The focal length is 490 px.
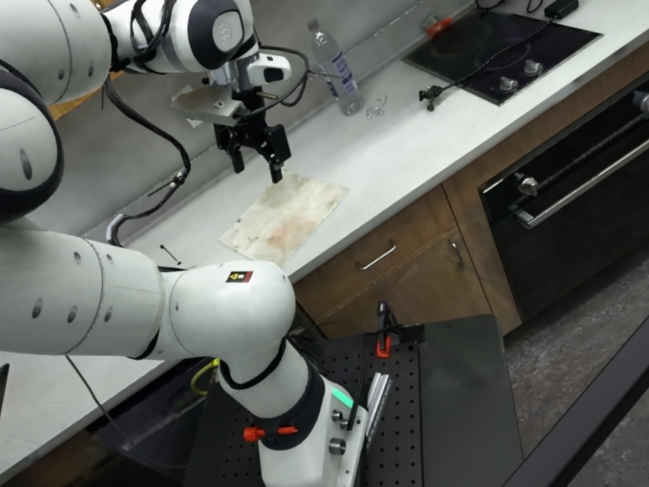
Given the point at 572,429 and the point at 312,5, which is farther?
the point at 312,5

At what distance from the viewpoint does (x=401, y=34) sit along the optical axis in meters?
1.599

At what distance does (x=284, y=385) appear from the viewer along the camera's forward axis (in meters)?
0.676

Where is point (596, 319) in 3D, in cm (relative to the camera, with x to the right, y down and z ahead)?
(91.4, 25.6, 167.8)

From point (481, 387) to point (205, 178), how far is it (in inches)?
44.23

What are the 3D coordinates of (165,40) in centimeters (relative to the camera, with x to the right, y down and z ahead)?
(-20.5, -26.1, 62.7)

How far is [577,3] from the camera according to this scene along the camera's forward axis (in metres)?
1.323

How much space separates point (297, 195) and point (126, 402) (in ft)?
2.238

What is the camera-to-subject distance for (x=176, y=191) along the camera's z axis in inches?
62.77

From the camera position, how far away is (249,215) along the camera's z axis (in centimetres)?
138.9

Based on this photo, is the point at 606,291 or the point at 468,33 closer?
the point at 468,33

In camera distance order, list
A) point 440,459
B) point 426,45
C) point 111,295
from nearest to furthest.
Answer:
point 111,295 → point 440,459 → point 426,45

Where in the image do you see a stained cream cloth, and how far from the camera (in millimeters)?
[274,231], 1286 millimeters

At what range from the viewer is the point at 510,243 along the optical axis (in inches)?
54.38

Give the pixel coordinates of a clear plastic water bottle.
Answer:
[349,99]

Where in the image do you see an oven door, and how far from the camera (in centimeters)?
[557,235], 144.1 centimeters

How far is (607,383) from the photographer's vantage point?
30.4 centimetres

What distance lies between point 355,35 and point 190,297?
1260 mm

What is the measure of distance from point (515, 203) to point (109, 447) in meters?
1.214

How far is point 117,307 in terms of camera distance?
441 mm
